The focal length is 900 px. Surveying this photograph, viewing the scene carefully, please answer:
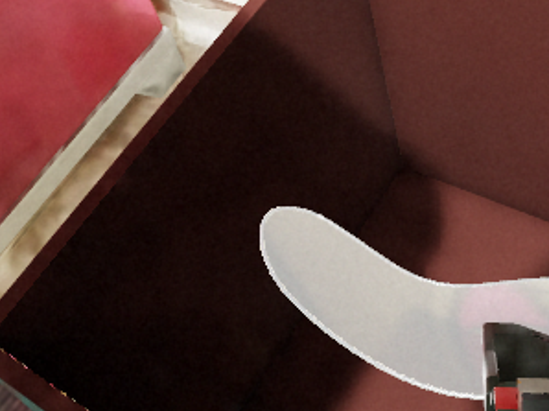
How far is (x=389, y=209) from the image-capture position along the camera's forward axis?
0.817 metres

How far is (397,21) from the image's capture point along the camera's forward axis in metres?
0.664

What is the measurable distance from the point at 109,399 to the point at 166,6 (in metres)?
0.558

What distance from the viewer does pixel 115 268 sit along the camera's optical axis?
532 mm

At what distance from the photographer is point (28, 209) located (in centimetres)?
88.3

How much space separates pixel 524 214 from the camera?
0.780 metres

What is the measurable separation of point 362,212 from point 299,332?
11.9 cm

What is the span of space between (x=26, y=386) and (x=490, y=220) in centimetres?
46.3

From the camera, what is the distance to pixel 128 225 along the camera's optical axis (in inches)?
20.72

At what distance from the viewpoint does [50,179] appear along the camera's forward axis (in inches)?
35.11

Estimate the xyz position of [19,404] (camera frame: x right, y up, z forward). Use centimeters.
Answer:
(-22.7, -17.6, 81.6)

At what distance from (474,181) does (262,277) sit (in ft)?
0.716

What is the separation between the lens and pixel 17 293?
476 mm

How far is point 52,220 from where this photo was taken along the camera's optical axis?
3.050ft

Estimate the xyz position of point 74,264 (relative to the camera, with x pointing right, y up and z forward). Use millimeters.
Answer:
(-110, -32, 499)

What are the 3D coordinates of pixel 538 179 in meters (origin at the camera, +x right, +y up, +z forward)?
(0.210, 0.021, 0.728)
